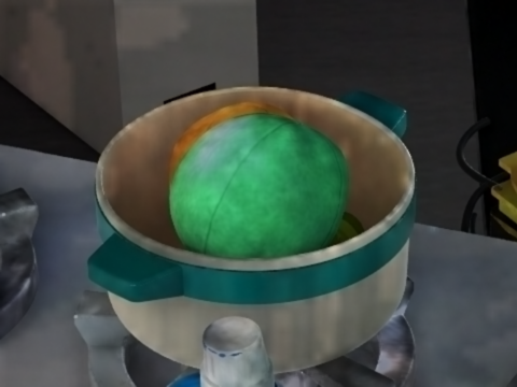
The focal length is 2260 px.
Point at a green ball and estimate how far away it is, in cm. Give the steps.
Pixel: (250, 189)
Endpoints: (171, 185), (348, 185)
Size in the image = 348 − 171 = 177 px
Actual size ≈ 6.6 cm
Depth = focal length × actual size ÷ size in the image = 2260 × 6.6 ÷ 177 = 84.3 cm
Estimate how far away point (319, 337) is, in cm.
85.1
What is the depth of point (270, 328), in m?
0.842
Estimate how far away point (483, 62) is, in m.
1.789
